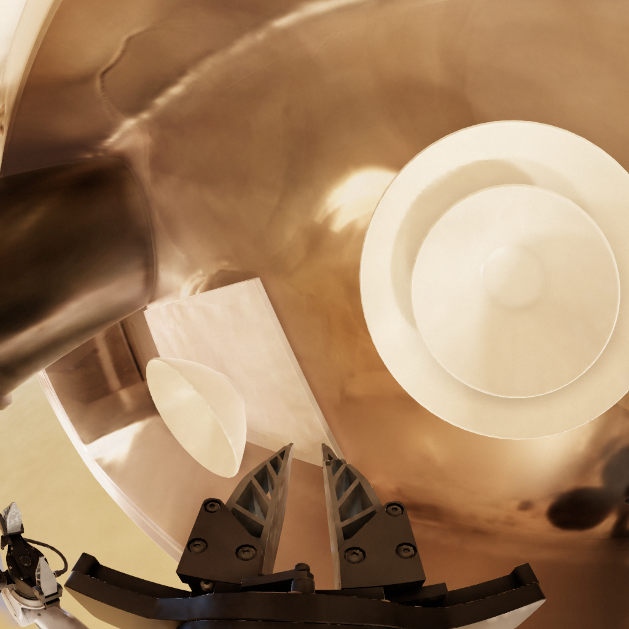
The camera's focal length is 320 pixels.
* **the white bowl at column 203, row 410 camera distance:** 39.0 cm
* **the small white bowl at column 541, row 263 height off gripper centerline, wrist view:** 9.5 cm up
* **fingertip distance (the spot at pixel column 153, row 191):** 34.5 cm
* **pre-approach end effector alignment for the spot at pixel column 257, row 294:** 4.8 cm left, then 5.3 cm up
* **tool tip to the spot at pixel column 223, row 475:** 24.4 cm
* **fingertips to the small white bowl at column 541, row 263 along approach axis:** 0.7 cm
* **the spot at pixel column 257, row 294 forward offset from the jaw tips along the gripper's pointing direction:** 14.3 cm
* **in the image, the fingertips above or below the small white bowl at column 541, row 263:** Below
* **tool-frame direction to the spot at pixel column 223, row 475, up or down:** Down
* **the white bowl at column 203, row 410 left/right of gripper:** Left
